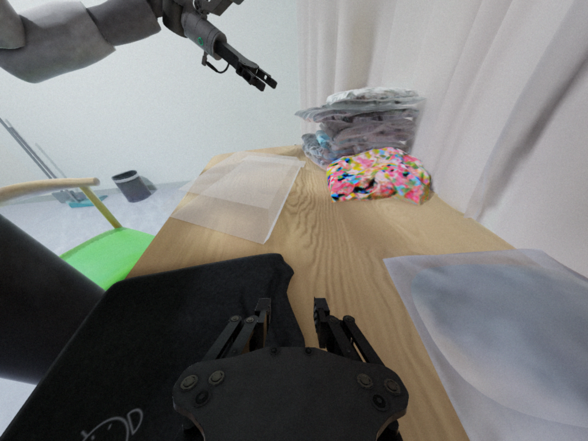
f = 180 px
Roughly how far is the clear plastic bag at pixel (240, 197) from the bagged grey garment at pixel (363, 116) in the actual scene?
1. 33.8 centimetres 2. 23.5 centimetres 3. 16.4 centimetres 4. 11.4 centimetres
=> 1.
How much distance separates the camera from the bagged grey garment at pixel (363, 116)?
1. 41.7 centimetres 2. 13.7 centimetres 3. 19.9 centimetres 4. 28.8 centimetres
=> 1.
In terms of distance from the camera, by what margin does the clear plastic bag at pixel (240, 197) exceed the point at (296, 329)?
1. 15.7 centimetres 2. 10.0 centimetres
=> 1.
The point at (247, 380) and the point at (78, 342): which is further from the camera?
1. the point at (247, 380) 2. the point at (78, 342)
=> 2.
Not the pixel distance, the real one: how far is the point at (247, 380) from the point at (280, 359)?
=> 1.6 centimetres
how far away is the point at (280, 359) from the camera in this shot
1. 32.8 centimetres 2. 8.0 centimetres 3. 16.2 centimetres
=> 2.
